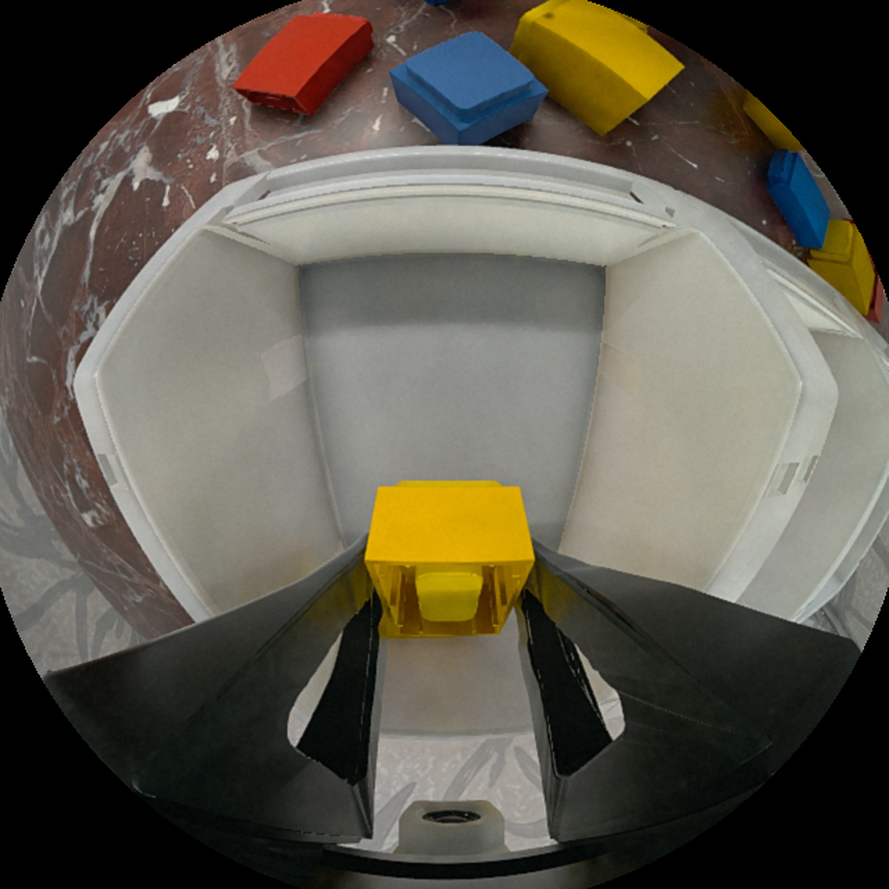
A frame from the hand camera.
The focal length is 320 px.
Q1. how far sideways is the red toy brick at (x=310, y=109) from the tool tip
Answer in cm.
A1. Maybe 4.5 cm to the left.

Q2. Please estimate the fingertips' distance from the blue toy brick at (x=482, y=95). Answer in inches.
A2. That's about 4.8 in.

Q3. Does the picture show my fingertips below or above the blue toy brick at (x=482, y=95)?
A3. In the picture, the fingertips are below the blue toy brick at (x=482, y=95).

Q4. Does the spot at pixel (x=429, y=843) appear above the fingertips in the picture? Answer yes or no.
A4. No.

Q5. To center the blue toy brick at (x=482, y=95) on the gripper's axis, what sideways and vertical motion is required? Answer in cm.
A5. Go 0.9 cm to the right and 12.2 cm up.

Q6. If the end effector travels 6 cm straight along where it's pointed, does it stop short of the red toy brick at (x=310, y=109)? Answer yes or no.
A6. no

